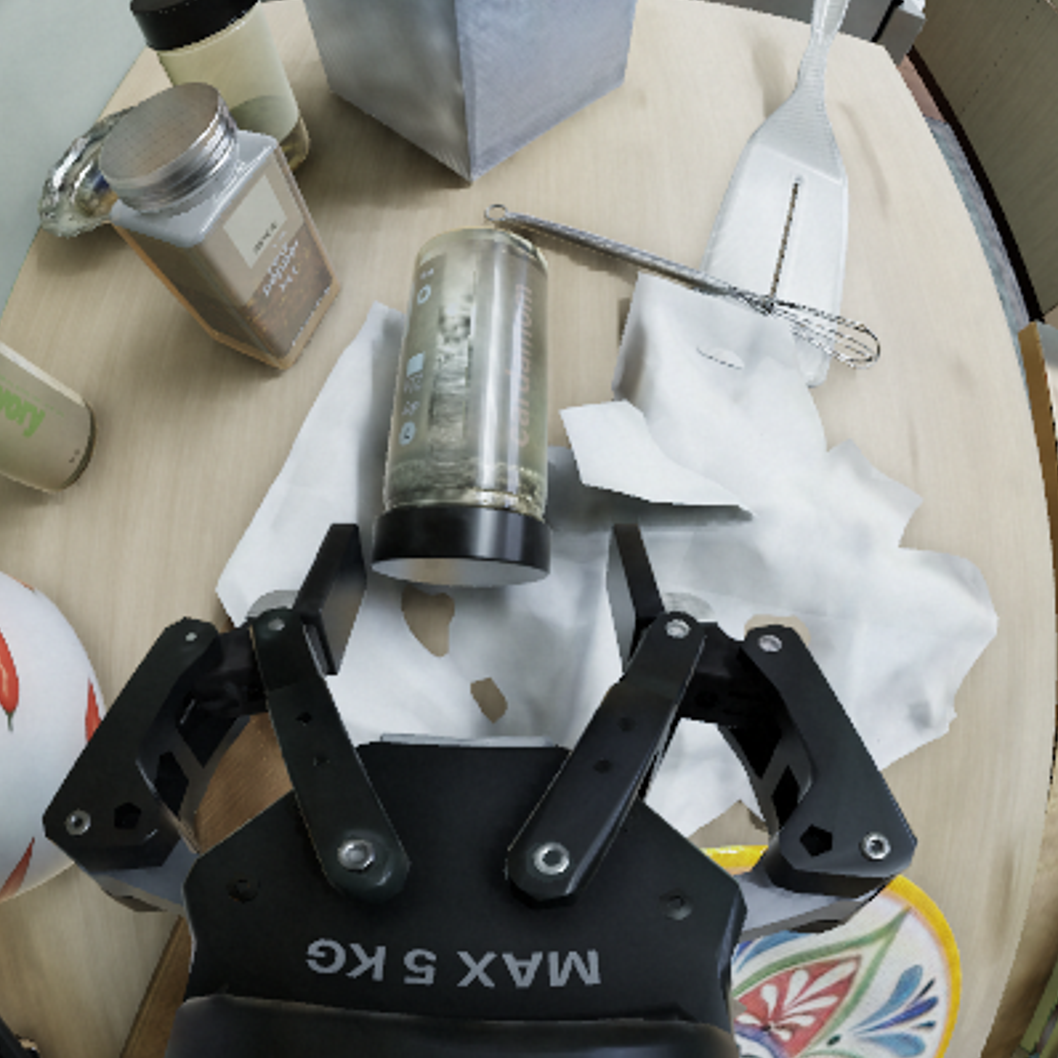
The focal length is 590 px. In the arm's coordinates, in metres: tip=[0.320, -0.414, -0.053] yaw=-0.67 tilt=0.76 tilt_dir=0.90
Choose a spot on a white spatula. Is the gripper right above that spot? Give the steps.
White spatula: pixel (742, 237)
Going straight down, the gripper lands at: (488, 549)
Offset right in the picture ≈ 0.107 m
Offset up in the picture ≈ 0.132 m
Picture right, in the arm's axes = (cos(yaw), sin(yaw)) = (cos(-0.67), sin(-0.67)) = (0.784, -0.621)
Picture up, in the arm's axes = (-sin(yaw), cos(yaw)) = (0.621, 0.784)
Move = offset right × picture right + offset up × picture up = 0.107 × (0.784, -0.621) + 0.132 × (0.621, 0.784) = (0.166, 0.037) m
Target = tip + move = (0.320, -0.414) + (0.166, 0.037) = (0.486, -0.377) m
Distance to move = √(0.166² + 0.037²) = 0.170 m
Lined up (within 0.02 m)? 0.170 ≥ 0.02, so no
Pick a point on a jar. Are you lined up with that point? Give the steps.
Jar: pixel (25, 423)
Going straight down, the gripper lands at: (488, 549)
Offset right in the picture ≈ -0.169 m
Offset up in the picture ≈ 0.032 m
Picture right, in the arm's axes = (cos(yaw), sin(yaw)) = (cos(-0.67), sin(-0.67)) = (0.784, -0.621)
Picture up, in the arm's axes = (-sin(yaw), cos(yaw)) = (0.621, 0.784)
Move = offset right × picture right + offset up × picture up = -0.169 × (0.784, -0.621) + 0.032 × (0.621, 0.784) = (-0.113, 0.130) m
Target = tip + move = (0.320, -0.414) + (-0.113, 0.130) = (0.207, -0.284) m
Distance to move = √((-0.113)² + 0.130²) = 0.172 m
Lined up (within 0.02 m)? 0.172 ≥ 0.02, so no
